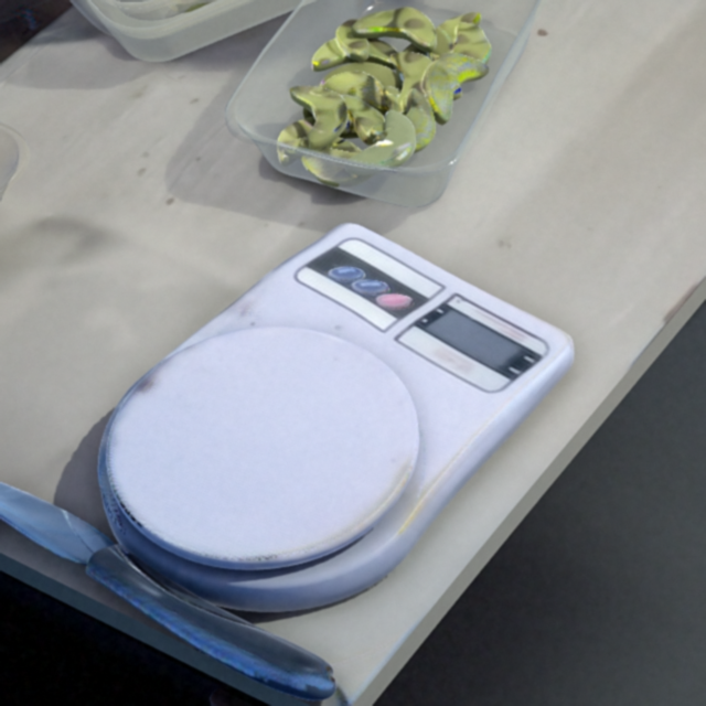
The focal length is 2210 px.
- further back: the palette knife located at [254, 644] or the plastic food container located at [158, 47]: The plastic food container.
- camera-to-point [223, 295] distance: 1148 mm.
- estimated depth of the crescent cookie located at [329, 120]: 1197 mm.
- the white kitchen scale located at [378, 398] depth (from camera): 1044 mm.
- closest to lens, point [620, 676] or point [196, 273]: Point [196, 273].
